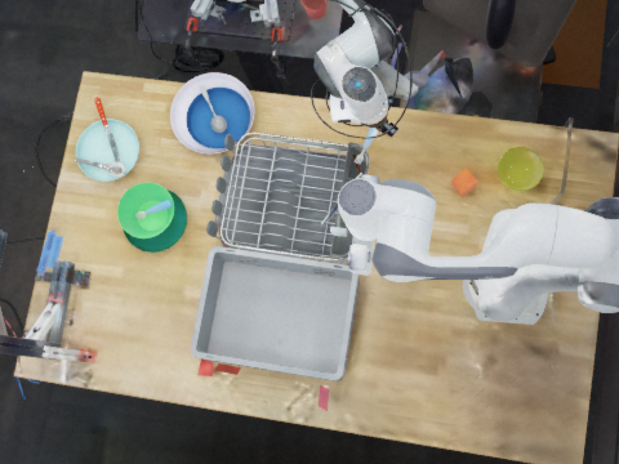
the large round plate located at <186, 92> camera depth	2.4 meters
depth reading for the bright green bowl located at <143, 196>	2.3 meters
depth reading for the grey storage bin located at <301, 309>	2.2 meters
